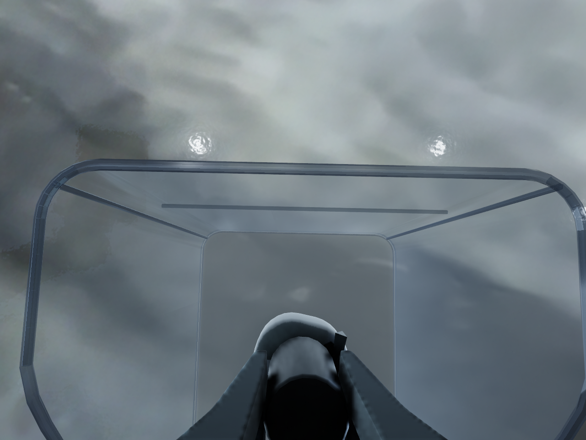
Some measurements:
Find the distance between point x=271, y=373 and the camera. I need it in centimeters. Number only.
10.8

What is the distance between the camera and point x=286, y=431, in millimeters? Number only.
88

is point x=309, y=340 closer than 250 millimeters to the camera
Yes

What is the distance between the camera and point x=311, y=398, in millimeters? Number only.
89

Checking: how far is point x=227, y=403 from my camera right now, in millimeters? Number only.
79

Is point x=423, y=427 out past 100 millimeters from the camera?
No

